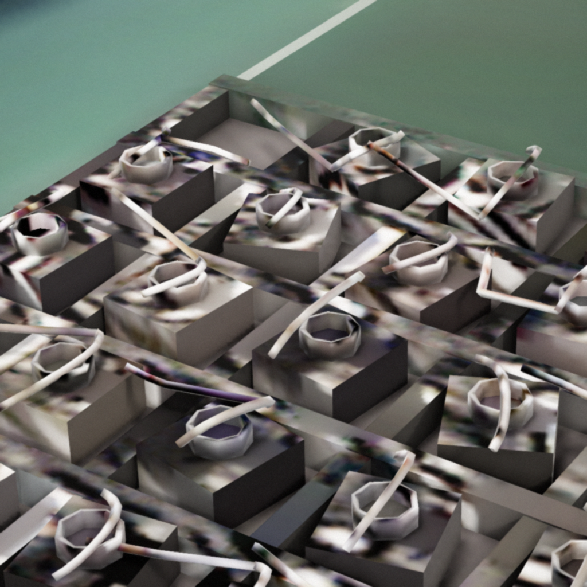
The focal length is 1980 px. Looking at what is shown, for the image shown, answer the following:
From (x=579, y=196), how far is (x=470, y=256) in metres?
0.047

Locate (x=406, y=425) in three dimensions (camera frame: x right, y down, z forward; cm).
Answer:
(2.6, 3.1, 46.0)

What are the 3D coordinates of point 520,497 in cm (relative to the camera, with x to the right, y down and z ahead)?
(5.0, 4.5, 43.5)

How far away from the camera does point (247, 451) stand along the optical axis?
17.58 inches

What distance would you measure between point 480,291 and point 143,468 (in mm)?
102

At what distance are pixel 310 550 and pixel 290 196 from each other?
144 millimetres

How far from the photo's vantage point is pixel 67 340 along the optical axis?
487 mm

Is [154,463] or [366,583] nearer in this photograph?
[366,583]

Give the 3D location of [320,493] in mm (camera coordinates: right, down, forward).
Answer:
(6, 44, 439)

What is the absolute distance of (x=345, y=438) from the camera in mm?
455

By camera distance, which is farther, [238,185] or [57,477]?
[238,185]

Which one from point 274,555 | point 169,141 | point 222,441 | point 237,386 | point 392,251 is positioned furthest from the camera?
point 169,141

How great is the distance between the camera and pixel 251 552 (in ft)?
1.381

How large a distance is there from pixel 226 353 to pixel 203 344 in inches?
0.54

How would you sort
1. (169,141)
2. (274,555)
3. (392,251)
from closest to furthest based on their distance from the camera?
(274,555), (392,251), (169,141)

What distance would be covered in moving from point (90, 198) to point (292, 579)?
0.606 feet

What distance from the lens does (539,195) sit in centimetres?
54.4

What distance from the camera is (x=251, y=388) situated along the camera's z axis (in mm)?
489

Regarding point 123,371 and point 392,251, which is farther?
point 392,251

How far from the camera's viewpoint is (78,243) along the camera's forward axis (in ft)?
1.731

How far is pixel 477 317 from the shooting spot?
515mm

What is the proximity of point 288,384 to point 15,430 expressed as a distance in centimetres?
6.6

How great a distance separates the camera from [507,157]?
1.870ft
